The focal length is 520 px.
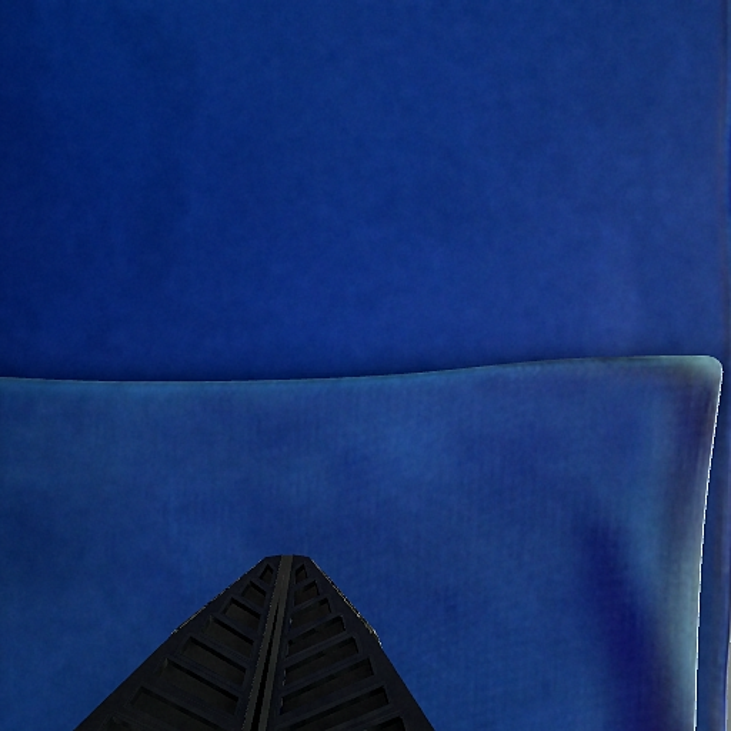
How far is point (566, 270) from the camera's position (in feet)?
0.502

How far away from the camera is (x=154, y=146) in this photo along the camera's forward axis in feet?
0.499

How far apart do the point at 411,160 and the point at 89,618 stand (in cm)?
16.1

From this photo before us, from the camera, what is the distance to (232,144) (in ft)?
0.498

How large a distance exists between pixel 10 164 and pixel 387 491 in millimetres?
145

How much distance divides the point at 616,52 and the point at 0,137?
0.181 meters

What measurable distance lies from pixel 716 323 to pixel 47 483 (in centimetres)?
19.7

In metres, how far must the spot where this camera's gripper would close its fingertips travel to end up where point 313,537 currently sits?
0.041

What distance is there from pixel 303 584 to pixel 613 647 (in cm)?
10.4

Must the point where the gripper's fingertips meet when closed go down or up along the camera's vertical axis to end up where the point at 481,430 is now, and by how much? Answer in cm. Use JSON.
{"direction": "up", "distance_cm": 3.2}

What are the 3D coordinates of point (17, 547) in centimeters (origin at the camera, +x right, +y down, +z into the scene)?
(-9.8, 5.1, 14.8)

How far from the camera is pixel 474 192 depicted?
0.500 feet

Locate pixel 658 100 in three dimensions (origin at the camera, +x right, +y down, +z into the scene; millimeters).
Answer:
(86, -77, 153)

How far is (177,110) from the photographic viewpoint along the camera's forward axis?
0.152 meters

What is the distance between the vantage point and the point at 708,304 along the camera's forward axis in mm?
154

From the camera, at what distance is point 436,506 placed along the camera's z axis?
0.486 feet

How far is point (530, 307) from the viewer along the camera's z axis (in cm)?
15.3

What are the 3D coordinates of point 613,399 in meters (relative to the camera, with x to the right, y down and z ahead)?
(0.070, 0.010, 0.149)

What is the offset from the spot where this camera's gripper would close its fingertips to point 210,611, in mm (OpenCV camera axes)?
(-11, -8, -17)

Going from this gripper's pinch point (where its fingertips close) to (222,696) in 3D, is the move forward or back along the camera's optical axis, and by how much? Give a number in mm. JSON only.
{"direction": "back", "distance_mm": 29}

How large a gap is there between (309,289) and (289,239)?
0.051 feet

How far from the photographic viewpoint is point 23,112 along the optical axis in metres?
0.153
